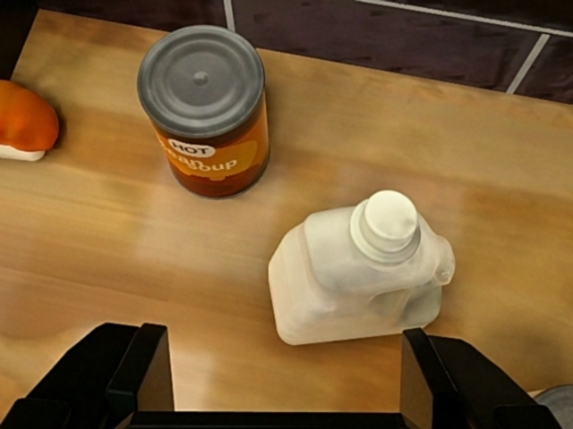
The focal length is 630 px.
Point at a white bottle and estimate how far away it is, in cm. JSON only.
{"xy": [319, 281], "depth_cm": 18.2}
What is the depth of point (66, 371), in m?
0.104
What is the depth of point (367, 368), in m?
0.240
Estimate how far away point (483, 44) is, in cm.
25.1
